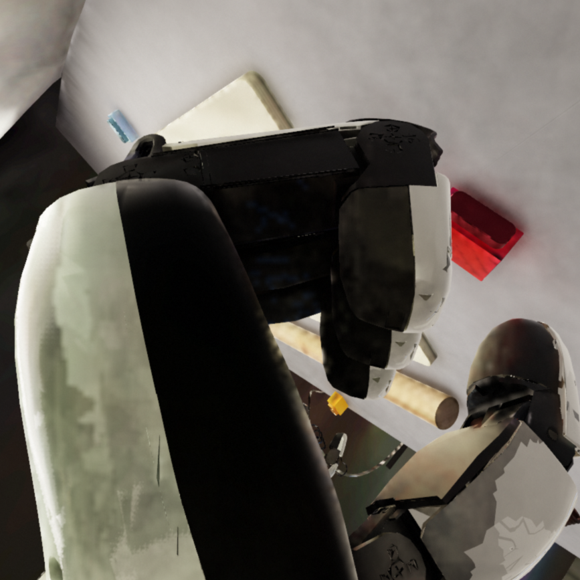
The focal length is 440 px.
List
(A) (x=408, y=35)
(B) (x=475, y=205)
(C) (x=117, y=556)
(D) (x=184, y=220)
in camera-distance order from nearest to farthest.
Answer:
(C) (x=117, y=556) < (D) (x=184, y=220) < (A) (x=408, y=35) < (B) (x=475, y=205)

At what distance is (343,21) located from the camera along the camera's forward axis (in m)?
0.155

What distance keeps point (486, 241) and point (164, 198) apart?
0.428 feet

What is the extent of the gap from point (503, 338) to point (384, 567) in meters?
0.085

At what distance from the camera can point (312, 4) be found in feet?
0.521

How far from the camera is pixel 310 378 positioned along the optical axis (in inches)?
30.34

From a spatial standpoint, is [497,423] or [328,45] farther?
[328,45]

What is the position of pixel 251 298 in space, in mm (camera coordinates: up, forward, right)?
(-1, 69, -6)

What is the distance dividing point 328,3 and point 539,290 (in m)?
0.140

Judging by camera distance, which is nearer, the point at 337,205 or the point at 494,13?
the point at 337,205

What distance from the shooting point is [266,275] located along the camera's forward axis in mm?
109

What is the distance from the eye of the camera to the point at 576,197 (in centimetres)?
14.2

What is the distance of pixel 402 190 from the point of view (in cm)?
8.5

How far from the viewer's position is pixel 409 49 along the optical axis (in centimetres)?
14.4

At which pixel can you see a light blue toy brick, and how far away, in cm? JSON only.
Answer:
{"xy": [128, 133], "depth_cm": 43.7}

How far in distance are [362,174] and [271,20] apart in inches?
5.12

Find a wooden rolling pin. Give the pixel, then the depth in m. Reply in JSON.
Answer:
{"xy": [441, 409], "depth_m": 0.335}

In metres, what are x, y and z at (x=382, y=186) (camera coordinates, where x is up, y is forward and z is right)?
(0.021, 0.088, 0.019)

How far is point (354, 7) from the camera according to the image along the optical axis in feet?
0.482
